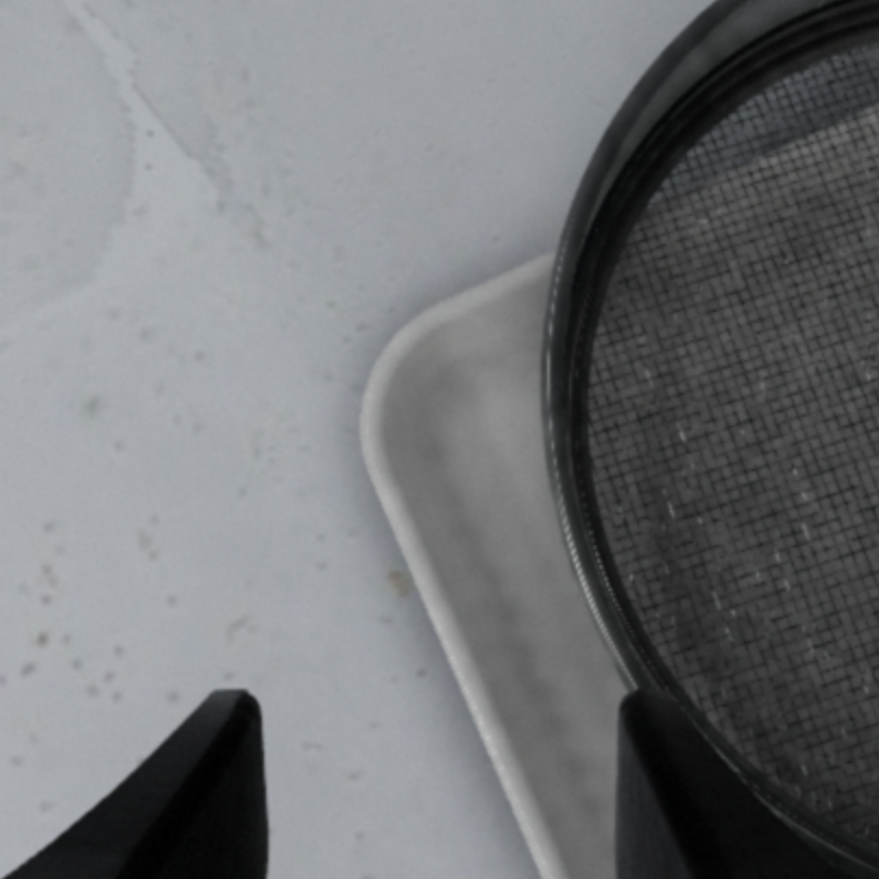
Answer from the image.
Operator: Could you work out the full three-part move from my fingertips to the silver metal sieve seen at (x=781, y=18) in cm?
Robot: 6.9 cm right, 8.4 cm up, 14.7 cm forward
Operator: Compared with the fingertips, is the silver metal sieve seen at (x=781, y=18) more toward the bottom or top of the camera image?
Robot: top
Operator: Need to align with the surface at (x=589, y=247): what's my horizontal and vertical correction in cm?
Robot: 2.7 cm right, 3.5 cm up
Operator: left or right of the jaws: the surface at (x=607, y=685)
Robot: right
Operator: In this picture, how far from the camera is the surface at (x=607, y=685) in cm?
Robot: around 24.2 cm
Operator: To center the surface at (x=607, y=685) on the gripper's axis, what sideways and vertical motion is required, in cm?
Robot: 3.0 cm right, 5.4 cm down
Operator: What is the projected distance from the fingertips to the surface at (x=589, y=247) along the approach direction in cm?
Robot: around 13.3 cm
